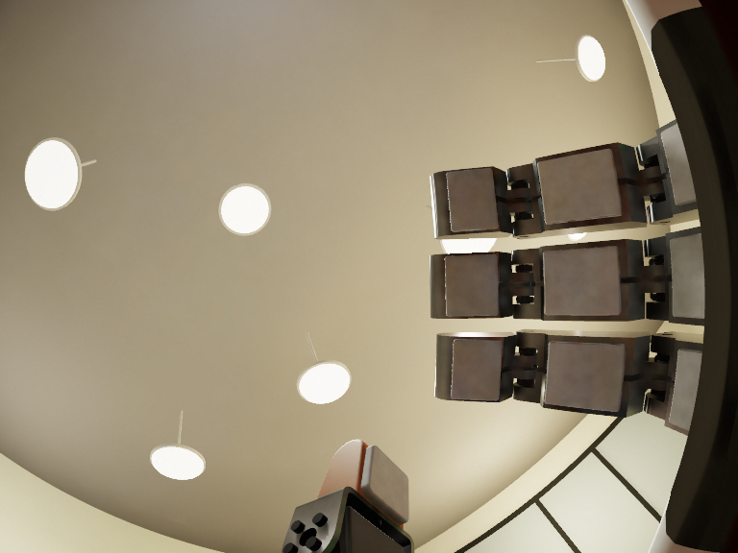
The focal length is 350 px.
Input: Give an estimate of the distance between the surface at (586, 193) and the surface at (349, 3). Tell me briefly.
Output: About 1.42 metres.
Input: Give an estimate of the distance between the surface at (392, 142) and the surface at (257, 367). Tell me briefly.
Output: About 1.22 metres.
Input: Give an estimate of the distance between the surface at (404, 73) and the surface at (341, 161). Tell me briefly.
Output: About 0.46 metres.
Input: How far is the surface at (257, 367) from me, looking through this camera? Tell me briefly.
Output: Around 1.60 metres.
